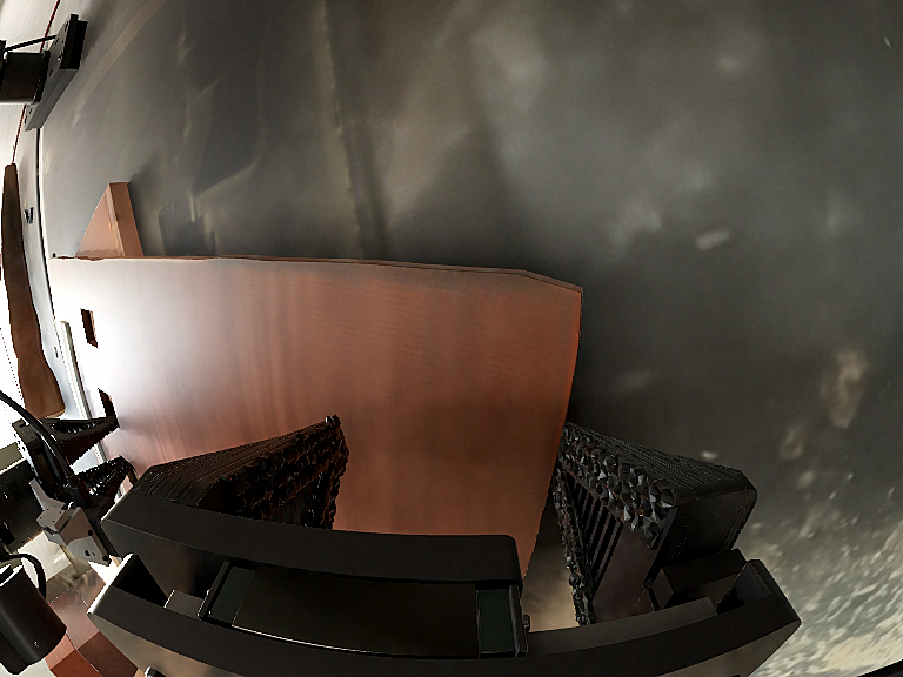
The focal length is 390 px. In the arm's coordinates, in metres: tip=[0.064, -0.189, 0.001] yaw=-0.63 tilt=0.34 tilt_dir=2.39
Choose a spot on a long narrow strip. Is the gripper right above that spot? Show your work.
Long narrow strip: pixel (79, 390)
Where the gripper would land: (451, 429)
Error right in the picture ≈ -0.377 m
Error up in the picture ≈ -0.052 m (measured in the arm's xy plane; from this camera angle, the point appears above the landing spot)
Picture right, in the arm's axes = (cos(yaw), sin(yaw)) = (cos(-0.63), sin(-0.63)) = (0.808, -0.589)
Picture up, in the arm's axes = (-sin(yaw), cos(yaw)) = (0.589, 0.808)
Move = error right × picture right + error up × picture up = -0.377 × (0.808, -0.589) + (-0.052) × (0.589, 0.808) = (-0.335, 0.180) m
Target = tip + move = (0.064, -0.189) + (-0.335, 0.180) = (-0.271, -0.009) m
Length of the move = √((-0.335)² + 0.180²) = 0.380 m
Lined up (within 0.02 m)? 0.380 ≥ 0.02, so no
